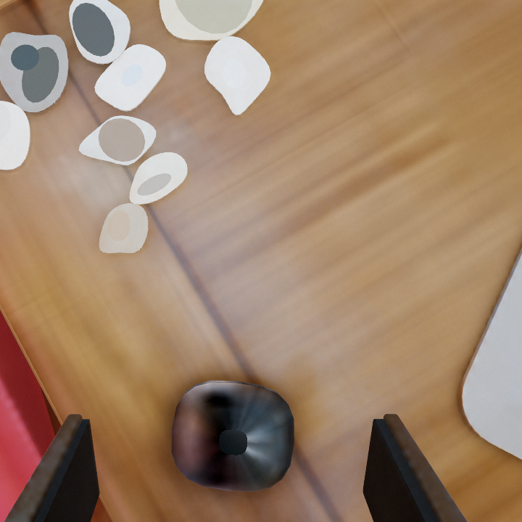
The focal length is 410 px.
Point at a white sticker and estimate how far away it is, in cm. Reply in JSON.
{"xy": [221, 67], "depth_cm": 19.8}
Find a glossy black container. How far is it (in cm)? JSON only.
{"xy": [231, 425], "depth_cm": 16.0}
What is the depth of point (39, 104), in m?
0.196
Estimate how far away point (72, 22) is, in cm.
20.1
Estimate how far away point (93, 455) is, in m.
0.119
